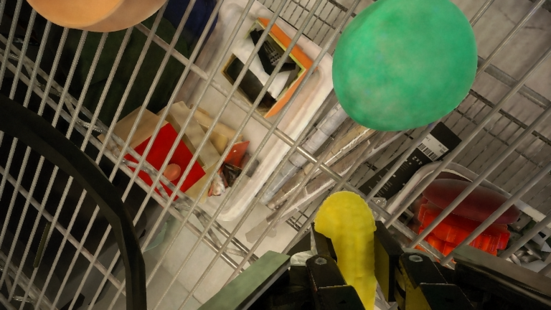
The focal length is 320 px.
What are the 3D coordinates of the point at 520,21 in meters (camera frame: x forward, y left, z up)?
(0.163, -0.127, 0.069)

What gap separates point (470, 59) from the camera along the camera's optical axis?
0.13m

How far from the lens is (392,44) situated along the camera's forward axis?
0.13 metres

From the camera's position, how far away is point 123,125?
51.7 cm

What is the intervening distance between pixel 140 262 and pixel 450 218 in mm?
585

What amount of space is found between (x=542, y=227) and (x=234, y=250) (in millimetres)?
211

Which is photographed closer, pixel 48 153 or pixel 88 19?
pixel 48 153

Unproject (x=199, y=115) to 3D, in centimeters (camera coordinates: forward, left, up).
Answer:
(70.2, 16.9, 8.7)

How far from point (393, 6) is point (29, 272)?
70.7 centimetres

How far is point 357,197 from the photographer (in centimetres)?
15.1

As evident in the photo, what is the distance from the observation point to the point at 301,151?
0.22m

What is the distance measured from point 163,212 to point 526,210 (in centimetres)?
62.6

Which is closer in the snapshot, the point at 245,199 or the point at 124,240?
the point at 124,240

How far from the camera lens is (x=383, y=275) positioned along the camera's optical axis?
0.448 ft

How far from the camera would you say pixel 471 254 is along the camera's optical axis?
0.11m

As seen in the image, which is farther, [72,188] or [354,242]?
[72,188]

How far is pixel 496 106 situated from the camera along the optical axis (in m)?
0.17

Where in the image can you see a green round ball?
(385, 41)
